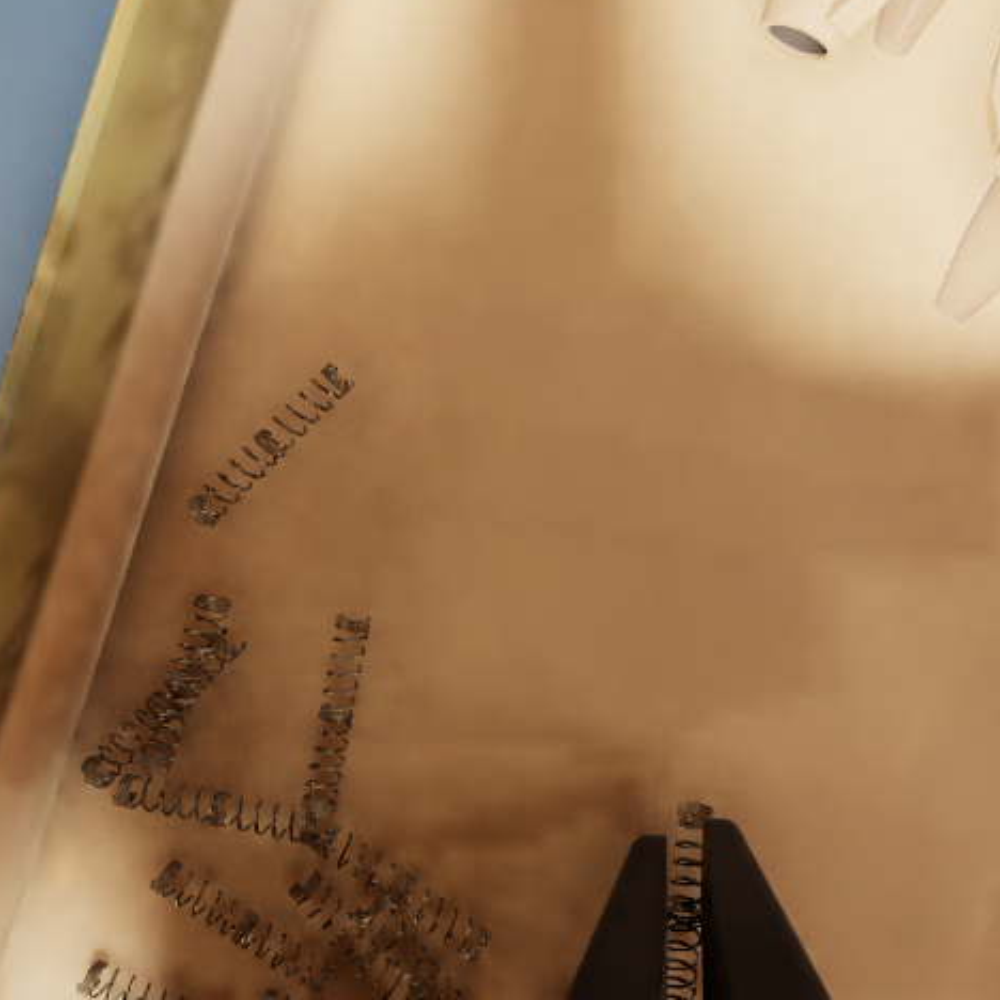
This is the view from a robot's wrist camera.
**Question:** fingers to the spring at (219, 607) how far
(in metres)
**Answer:** 0.059

